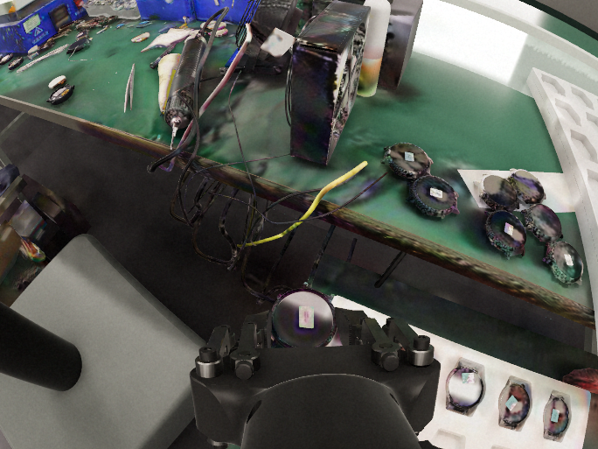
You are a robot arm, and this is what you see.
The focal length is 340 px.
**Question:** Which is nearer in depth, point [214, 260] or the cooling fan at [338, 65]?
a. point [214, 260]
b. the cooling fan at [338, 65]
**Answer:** b

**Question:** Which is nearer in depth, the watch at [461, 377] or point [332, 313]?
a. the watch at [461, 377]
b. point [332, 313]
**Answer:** b

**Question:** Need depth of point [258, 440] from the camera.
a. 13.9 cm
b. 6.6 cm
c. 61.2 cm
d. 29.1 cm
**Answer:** b

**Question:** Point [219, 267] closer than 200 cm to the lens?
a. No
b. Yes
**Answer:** b

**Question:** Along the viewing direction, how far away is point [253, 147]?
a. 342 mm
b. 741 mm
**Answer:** a

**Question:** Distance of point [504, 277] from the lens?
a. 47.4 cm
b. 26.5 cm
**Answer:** b

